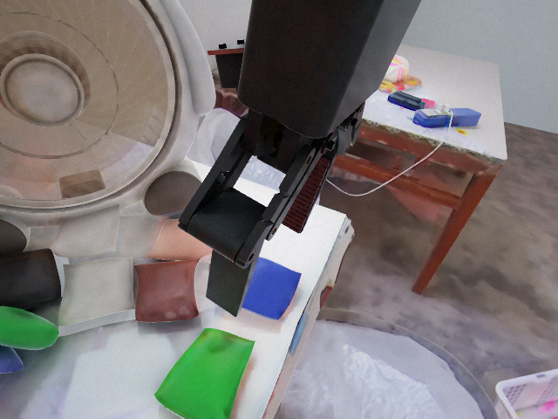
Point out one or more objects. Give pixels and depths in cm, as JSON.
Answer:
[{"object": "reddish-brown bag", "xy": [170, 293], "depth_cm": 26.4}, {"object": "light grey bag", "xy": [89, 286], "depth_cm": 26.2}, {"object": "green bag", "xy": [198, 391], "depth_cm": 21.4}]

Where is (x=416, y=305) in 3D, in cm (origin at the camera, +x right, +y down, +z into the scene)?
(49.0, 34.0, 122.6)

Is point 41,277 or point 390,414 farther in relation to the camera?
point 390,414

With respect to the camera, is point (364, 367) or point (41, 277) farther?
point (364, 367)

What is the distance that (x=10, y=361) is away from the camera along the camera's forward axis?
0.219 metres

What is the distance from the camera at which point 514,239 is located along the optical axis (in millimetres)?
1540

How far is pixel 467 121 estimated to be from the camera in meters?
0.977

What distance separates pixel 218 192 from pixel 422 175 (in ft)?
3.198

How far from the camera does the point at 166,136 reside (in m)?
0.311

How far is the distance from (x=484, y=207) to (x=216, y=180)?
1891 mm

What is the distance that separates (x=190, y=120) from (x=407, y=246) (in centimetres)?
131.7

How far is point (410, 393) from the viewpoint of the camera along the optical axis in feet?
2.241

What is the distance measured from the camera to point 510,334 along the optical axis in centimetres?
115.9

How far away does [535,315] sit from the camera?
1227 millimetres

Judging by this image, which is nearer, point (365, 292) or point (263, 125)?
point (263, 125)

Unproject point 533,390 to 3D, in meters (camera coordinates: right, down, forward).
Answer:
(0.602, 0.428, 0.814)

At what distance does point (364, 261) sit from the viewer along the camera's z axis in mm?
1372

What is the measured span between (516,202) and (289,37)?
6.737 feet
